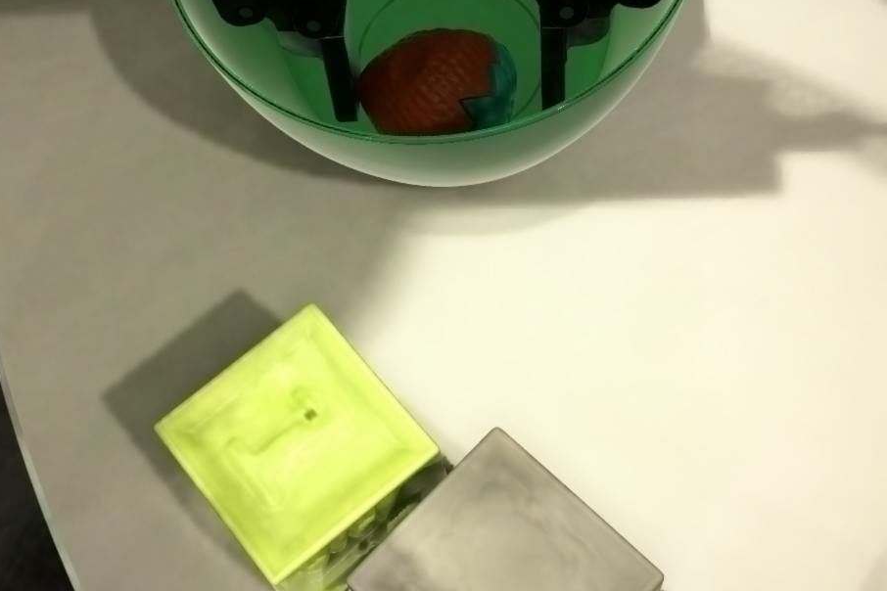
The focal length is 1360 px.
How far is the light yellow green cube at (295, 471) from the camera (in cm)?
34.0
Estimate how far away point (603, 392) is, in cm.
39.7
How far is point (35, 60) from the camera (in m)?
0.47
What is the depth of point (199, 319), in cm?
42.2
